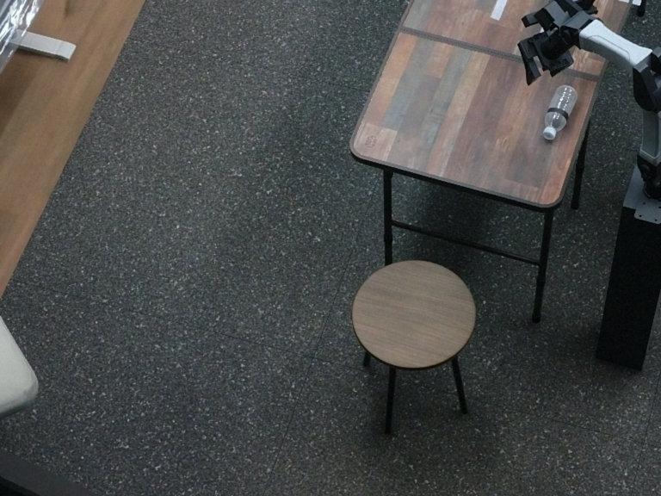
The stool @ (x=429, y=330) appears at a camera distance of 14.5 ft.
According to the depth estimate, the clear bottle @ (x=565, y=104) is 14.5 ft from the camera.
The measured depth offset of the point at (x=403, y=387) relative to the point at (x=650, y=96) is 3.3 ft.
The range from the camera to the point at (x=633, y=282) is 14.6 ft.
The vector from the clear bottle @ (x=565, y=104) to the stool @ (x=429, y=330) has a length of 2.3 ft.
